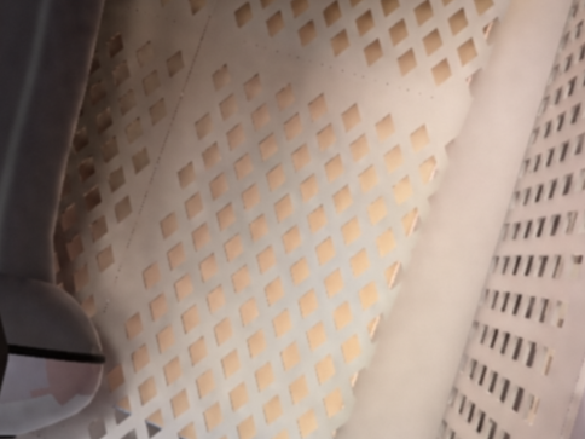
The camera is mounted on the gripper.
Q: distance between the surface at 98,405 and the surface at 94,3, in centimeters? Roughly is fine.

14 centimeters

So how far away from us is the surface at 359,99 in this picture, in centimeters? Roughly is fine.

Depth: 29 centimeters.

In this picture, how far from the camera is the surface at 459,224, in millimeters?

Around 268 millimeters.

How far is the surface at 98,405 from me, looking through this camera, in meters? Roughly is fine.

Roughly 0.29 meters.

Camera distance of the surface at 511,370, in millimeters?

Depth: 198 millimeters.

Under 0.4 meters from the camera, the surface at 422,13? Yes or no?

Yes

